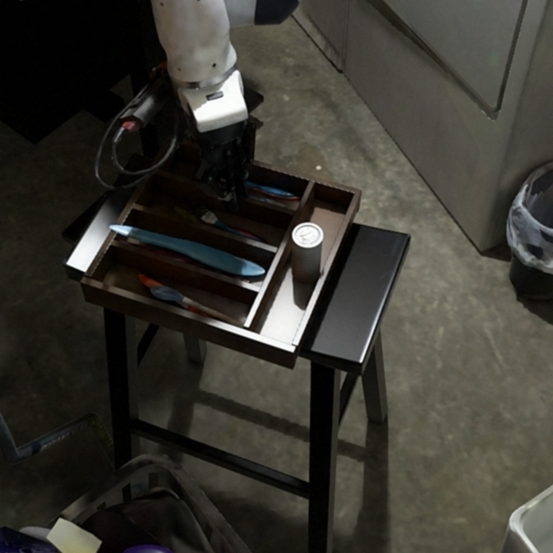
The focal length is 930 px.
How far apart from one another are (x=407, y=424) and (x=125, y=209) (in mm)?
879

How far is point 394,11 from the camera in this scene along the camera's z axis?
6.865 ft

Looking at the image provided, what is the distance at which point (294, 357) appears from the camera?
122.3 cm

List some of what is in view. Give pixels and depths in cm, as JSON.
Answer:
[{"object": "black wooden stool", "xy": [357, 264], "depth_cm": 133.5}, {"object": "spoon", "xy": [160, 294], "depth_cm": 127.8}, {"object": "paper", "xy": [66, 543], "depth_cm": 138.1}]

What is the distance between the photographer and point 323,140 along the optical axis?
240.0 cm

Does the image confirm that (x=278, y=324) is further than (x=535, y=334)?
No

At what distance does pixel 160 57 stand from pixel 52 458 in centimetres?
84.3

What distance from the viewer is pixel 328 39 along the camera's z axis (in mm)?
2508

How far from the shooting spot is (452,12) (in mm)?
1877

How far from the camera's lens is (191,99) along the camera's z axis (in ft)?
3.682

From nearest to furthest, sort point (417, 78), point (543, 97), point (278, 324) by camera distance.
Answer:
point (278, 324) → point (543, 97) → point (417, 78)

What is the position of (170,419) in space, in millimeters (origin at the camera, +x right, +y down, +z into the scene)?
(-218, 294, 1953)

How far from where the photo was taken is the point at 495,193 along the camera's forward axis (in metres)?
2.016

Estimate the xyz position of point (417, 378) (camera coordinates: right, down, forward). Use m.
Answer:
(0.302, 0.217, 2.006)

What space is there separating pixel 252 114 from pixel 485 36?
2.634 feet

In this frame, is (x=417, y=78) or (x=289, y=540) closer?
(x=289, y=540)

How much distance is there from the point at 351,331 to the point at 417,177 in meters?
1.140

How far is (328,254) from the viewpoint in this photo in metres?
1.341
